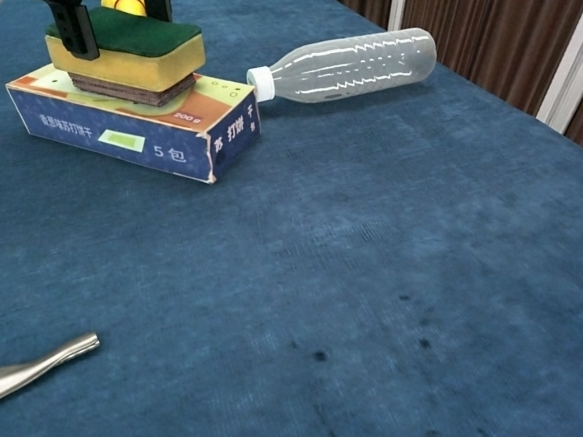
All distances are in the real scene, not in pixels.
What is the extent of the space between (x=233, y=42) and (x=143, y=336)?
0.496 metres

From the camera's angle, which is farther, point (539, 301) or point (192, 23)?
point (192, 23)

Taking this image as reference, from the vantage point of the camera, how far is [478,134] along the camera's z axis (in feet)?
1.379

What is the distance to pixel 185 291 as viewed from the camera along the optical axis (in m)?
0.264

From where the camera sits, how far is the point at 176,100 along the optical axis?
13.96 inches

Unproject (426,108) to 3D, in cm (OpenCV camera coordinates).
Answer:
(15.7, -12.7, 46.2)

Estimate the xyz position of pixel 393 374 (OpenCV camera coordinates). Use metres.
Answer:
(0.056, 0.086, 0.222)

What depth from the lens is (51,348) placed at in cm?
23.4

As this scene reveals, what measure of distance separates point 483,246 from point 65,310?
28.5 centimetres

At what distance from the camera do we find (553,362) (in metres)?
0.226

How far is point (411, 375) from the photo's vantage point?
8.71 inches

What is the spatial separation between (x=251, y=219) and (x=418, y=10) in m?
0.796

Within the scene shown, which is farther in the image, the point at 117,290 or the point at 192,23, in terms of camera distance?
the point at 192,23

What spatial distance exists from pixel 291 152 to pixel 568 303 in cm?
25.3

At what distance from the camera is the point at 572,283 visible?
0.885ft

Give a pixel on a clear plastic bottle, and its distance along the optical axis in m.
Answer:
(355, 67), 0.434 m

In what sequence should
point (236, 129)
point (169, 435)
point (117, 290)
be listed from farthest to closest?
point (236, 129) → point (117, 290) → point (169, 435)

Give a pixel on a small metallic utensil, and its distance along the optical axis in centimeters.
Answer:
(22, 376), 21.6 centimeters

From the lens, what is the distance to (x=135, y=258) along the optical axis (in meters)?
0.285
